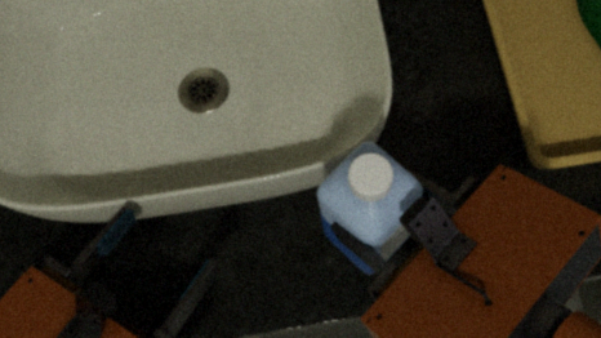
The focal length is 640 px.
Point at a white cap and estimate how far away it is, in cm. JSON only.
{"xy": [364, 179], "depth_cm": 46.7}
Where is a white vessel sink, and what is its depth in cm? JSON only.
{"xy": [283, 16], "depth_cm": 83.1}
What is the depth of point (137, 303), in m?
0.70
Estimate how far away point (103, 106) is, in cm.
77.9
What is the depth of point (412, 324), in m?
0.42
